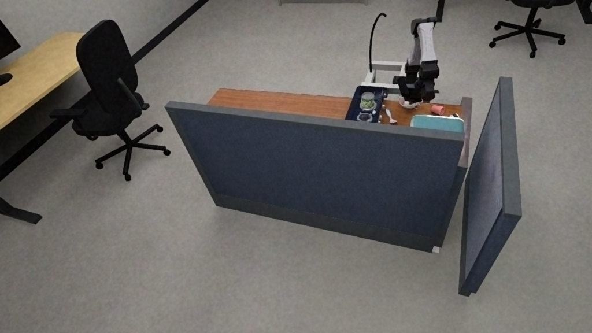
**Compute the depth of pixel column 297, row 111 in camera coordinates.**
Approximately 1.90 metres.

**Estimate the true distance between pixel column 402, row 70 and pixel column 98, row 59.**
Approximately 1.90 metres.

**Pixel column 428, row 70 is how far from pixel column 326, row 100?**
Approximately 0.59 metres.

**What's the z-distance of pixel column 326, row 100 from the camera?**
Approximately 1.93 metres.

**How far does pixel column 428, row 70 lie from the point of view of this shot?**
Approximately 1.49 metres.

